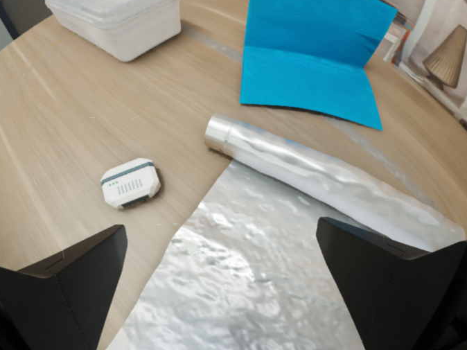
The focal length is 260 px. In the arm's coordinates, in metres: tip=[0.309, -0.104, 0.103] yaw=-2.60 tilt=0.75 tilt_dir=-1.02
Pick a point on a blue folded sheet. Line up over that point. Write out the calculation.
Blue folded sheet: at (337, 30)
Going straight down, the gripper lands at: (217, 266)
Offset right in the image ≈ 0.201 m
Offset up in the image ≈ 0.318 m
Image right, in the arm's axes = (cos(yaw), sin(yaw)) = (cos(-2.60), sin(-2.60)) = (-0.857, -0.516)
Image up, in the arm's axes = (-sin(yaw), cos(yaw)) = (0.516, -0.857)
Move = offset right · image right + offset up · image up = 0.201 · (-0.857, -0.516) + 0.318 · (0.516, -0.857) = (-0.008, -0.376) m
New position = tip + move = (0.309, -0.104) + (-0.008, -0.376) = (0.301, -0.480) m
Length of the move = √((-0.008)² + (-0.376)²) = 0.376 m
Lined up before moving (within 0.02 m)? 0.376 ≥ 0.02, so no
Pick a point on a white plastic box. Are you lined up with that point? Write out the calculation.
White plastic box: at (138, 12)
Going straight down, the gripper lands at: (217, 266)
Offset right in the image ≈ -0.095 m
Offset up in the image ≈ 0.327 m
Image right, in the arm's axes = (cos(yaw), sin(yaw)) = (cos(-2.60), sin(-2.60)) = (-0.857, -0.516)
Image up, in the arm's axes = (-sin(yaw), cos(yaw)) = (0.516, -0.857)
Move = offset right · image right + offset up · image up = -0.095 · (-0.857, -0.516) + 0.327 · (0.516, -0.857) = (0.250, -0.231) m
New position = tip + move = (0.309, -0.104) + (0.250, -0.231) = (0.559, -0.335) m
Length of the move = √(0.250² + (-0.231)²) = 0.340 m
Lined up (within 0.02 m)? 0.340 ≥ 0.02, so no
